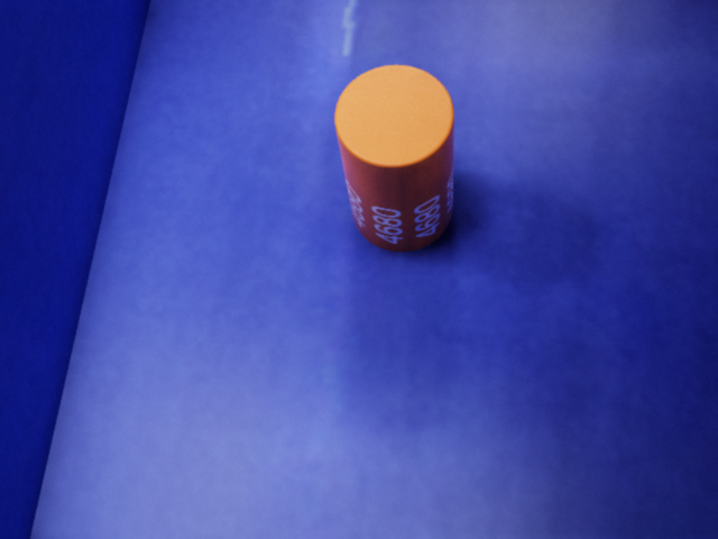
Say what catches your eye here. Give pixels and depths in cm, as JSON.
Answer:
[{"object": "orange cylinder", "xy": [416, 182], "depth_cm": 36.3}]

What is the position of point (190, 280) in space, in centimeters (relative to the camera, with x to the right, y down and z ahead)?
(-7.3, 0.5, 42.3)

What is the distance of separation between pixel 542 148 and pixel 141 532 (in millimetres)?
234

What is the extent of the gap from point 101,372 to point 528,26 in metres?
0.250

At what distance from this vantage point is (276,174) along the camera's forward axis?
440mm

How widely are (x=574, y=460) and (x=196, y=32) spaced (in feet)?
0.876

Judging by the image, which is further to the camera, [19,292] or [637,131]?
[637,131]

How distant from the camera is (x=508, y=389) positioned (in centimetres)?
39.2

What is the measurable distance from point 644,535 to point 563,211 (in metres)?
0.137

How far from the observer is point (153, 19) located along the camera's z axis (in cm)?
48.0

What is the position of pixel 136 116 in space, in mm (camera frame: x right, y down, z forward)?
(-104, -72, 458)

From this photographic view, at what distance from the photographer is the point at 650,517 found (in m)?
0.368

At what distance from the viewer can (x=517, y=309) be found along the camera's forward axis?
1.329 feet

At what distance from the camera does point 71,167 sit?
40.9 centimetres

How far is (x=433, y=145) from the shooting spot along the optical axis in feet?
1.152

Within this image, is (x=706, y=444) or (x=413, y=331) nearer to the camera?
(x=706, y=444)

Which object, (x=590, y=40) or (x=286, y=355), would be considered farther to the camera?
(x=590, y=40)

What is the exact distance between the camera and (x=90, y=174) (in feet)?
1.399
